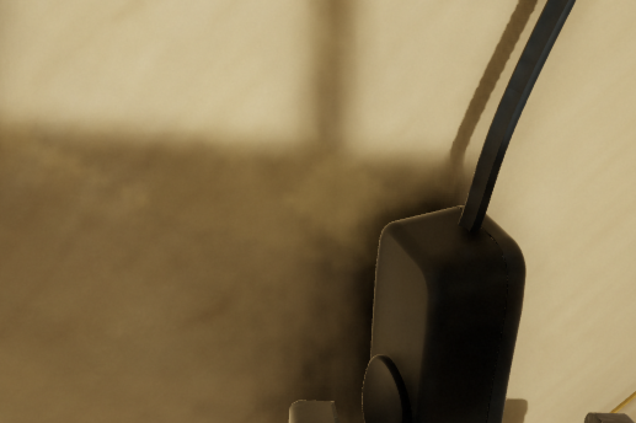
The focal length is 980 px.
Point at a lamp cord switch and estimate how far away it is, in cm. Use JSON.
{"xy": [448, 341], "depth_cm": 14.0}
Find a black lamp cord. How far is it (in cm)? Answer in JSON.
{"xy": [536, 46], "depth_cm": 13.1}
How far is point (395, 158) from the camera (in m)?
0.145
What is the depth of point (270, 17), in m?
0.125
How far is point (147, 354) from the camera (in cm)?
15.0
